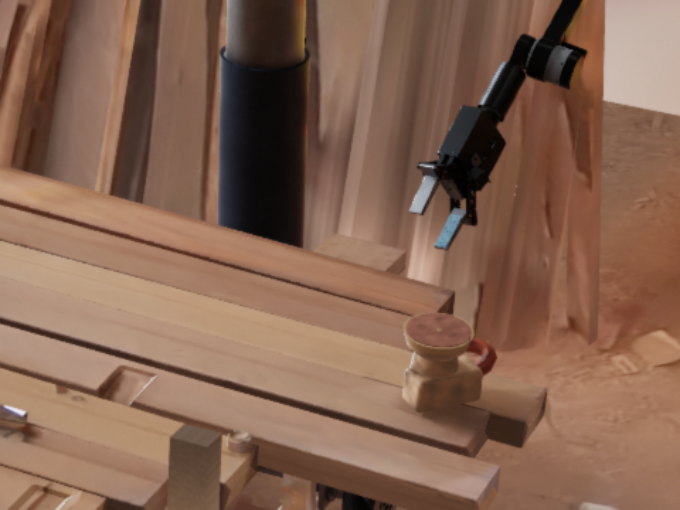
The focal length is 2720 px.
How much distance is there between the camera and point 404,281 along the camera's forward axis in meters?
4.138

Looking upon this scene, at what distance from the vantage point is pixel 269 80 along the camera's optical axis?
4677 millimetres

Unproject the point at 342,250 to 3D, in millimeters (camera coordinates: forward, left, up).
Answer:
(4309, -3, 8)

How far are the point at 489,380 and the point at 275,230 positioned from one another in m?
0.994

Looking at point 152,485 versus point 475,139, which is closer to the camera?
point 152,485

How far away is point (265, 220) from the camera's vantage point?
479.7cm

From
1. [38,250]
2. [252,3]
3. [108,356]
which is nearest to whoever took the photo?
[108,356]

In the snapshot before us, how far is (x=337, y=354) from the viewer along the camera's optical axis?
3933 mm

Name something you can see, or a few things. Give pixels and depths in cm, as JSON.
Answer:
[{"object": "brown plank", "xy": [384, 332], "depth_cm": 399.9}]

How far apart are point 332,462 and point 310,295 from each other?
0.447 meters

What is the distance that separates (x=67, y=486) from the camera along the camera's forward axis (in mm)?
3588

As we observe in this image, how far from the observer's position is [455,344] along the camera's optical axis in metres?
3.764

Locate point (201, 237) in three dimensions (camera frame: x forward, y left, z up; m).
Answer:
(4.215, 0.214, 0.027)

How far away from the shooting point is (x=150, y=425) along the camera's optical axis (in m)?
3.732

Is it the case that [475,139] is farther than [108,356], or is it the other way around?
[475,139]

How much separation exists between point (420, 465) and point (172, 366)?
0.414 m

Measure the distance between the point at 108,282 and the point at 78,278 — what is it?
0.150 feet

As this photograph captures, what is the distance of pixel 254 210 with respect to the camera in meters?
4.788
